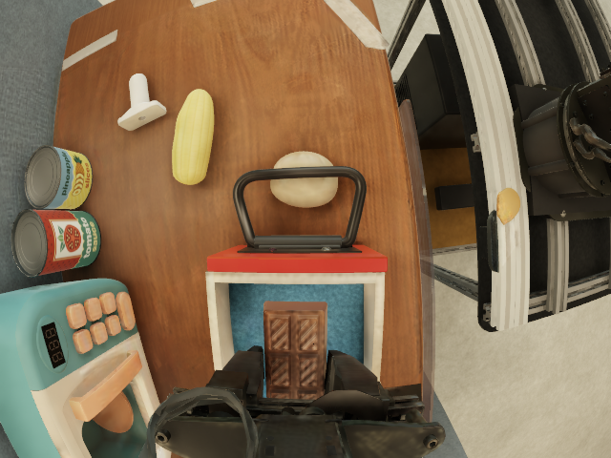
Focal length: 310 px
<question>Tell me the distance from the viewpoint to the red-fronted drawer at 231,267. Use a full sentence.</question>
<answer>The distance between the lens and the red-fronted drawer at 231,267 is 18.3cm.</answer>
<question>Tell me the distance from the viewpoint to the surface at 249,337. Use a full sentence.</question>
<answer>The distance between the lens and the surface at 249,337 is 21.7cm.</answer>
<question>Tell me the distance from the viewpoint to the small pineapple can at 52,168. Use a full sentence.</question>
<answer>The distance between the lens and the small pineapple can at 52,168 is 22.3cm.</answer>
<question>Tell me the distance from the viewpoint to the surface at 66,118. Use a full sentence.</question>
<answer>The distance between the lens and the surface at 66,118 is 27.2cm.</answer>
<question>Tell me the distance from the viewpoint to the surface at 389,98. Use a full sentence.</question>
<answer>The distance between the lens and the surface at 389,98 is 25.9cm.</answer>
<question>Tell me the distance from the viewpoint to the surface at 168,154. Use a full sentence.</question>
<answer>The distance between the lens and the surface at 168,154 is 26.9cm.</answer>
